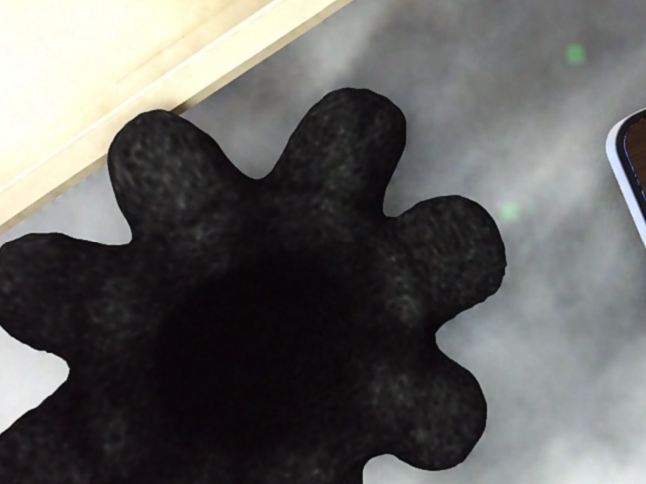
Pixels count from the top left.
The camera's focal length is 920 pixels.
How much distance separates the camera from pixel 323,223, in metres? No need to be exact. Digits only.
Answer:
0.15
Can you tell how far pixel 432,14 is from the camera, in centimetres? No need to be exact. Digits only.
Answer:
19
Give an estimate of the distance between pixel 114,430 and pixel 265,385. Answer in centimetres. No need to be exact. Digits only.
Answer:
3
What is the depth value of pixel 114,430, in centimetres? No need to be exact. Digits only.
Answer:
15
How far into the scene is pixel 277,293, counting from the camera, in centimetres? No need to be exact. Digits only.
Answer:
18
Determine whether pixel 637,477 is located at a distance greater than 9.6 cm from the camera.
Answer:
Yes.
